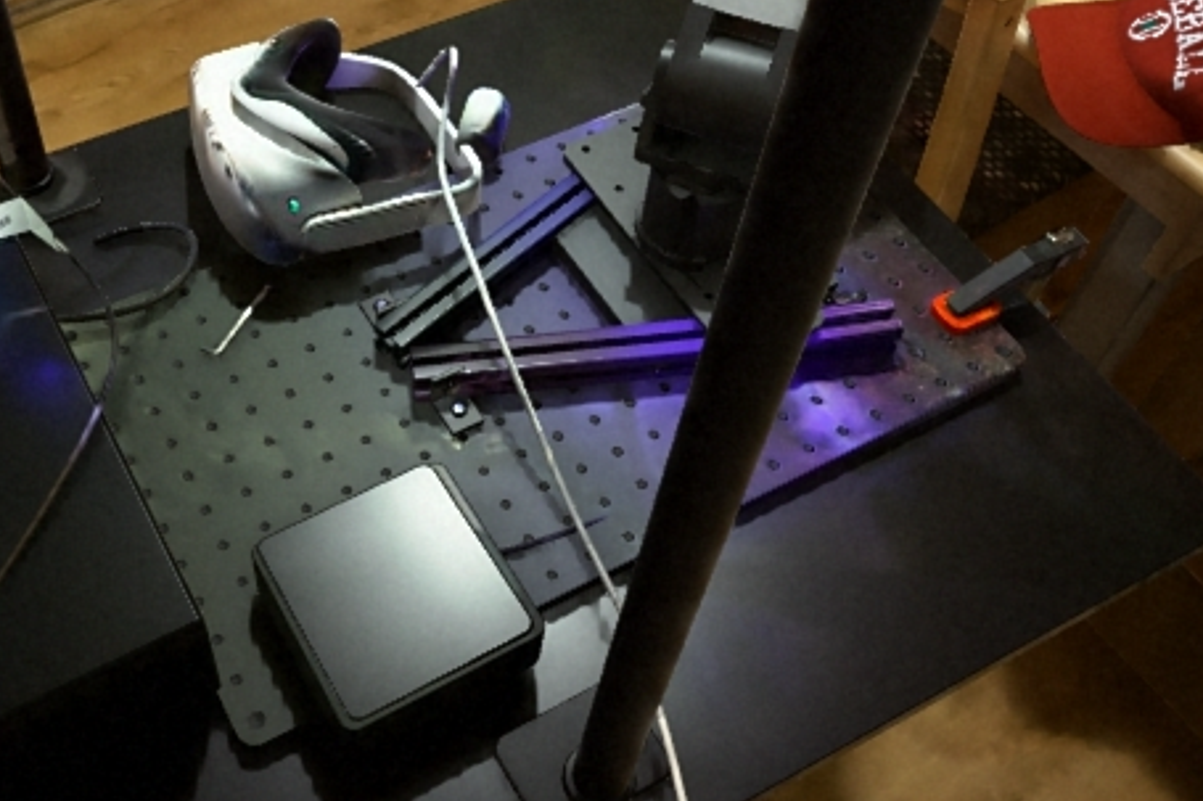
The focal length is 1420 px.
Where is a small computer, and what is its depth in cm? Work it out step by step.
Pixel: (376, 580)
Endpoints: (345, 499), (454, 707)
Size in the image = √((454 − 345)² + (707 − 499)²) = 235 px
Actual size ≈ 12.4 cm
Distance = focal length × actual size / size in the image = 1420 × 12.4 / 235 = 74.9 cm
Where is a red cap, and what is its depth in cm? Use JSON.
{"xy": [1188, 43], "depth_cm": 115.7}
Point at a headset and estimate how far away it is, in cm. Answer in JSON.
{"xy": [278, 157], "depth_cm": 86.1}
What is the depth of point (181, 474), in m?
0.82
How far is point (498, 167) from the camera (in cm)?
97.2
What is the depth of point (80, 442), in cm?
72.4
